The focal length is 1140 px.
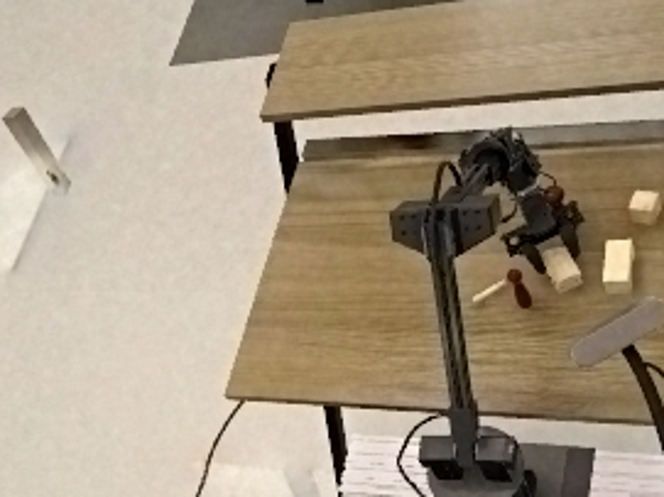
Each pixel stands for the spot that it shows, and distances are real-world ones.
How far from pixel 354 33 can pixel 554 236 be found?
42.3 cm

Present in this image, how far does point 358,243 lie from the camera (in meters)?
1.614

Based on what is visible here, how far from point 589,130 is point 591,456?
0.484 m

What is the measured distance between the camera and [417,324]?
149.8cm

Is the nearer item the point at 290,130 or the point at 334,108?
the point at 334,108

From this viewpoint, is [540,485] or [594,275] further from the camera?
[594,275]

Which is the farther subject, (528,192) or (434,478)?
(528,192)

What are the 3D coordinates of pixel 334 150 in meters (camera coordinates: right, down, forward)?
(0.003, -0.147, 1.738)

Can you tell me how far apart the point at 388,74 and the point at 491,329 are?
387 mm

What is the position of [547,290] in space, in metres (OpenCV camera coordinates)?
(0.269, 0.053, 1.461)

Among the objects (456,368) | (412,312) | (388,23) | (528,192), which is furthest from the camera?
(388,23)

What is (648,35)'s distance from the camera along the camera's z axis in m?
1.469

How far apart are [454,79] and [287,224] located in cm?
32.3

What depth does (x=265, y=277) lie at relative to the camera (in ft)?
5.371

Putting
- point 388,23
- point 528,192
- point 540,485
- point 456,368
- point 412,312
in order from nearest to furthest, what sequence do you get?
point 456,368, point 540,485, point 528,192, point 412,312, point 388,23

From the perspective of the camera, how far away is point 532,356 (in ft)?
4.631

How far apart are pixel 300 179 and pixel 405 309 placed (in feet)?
1.029

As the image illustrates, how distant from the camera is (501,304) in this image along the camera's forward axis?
57.94 inches

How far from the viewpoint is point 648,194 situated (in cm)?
145.7

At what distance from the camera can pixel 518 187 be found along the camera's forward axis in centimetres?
141.6

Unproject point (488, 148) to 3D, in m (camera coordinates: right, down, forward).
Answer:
(0.178, -0.113, 1.334)

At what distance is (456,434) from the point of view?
1200 millimetres

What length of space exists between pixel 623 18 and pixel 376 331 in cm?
50.3
